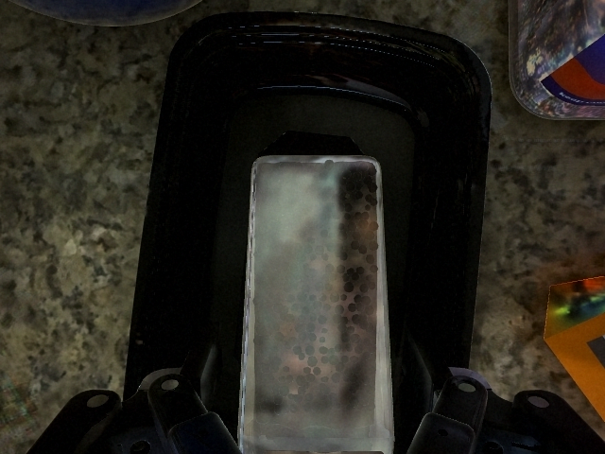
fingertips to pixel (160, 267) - 0.08 m
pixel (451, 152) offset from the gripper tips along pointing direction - 0.05 m
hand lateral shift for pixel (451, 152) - right 0.07 m
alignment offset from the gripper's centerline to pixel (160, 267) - left 0.07 m, then up 0.02 m
